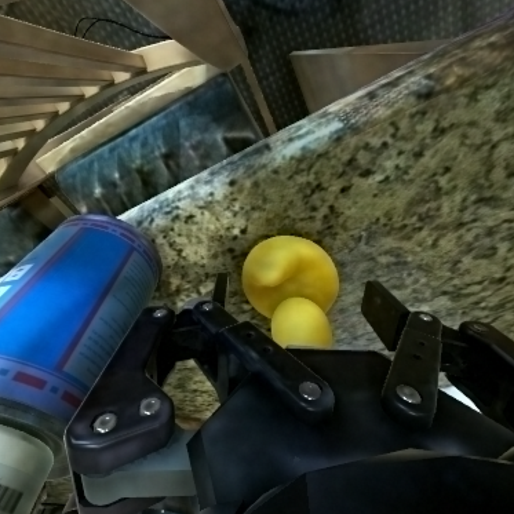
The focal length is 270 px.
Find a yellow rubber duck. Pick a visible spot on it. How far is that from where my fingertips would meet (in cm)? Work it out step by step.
Where the fingertips would meet: pixel (296, 285), depth ~ 17.1 cm
Yellow rubber duck: pixel (309, 279), depth ~ 16.4 cm
Ahead = object depth - fingertip depth = 16.4 - 17.1 = -0.7 cm
Right of the fingertips ~ 0.8 cm
Down from the fingertips ~ -0.4 cm
Distance = sqrt(ahead**2 + right**2 + down**2) = sqrt((-0.7)**2 + 0.8**2 + (-0.4)**2) = 1.1 cm
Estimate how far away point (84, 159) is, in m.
0.503
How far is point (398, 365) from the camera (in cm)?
8.0
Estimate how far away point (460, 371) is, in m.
0.111
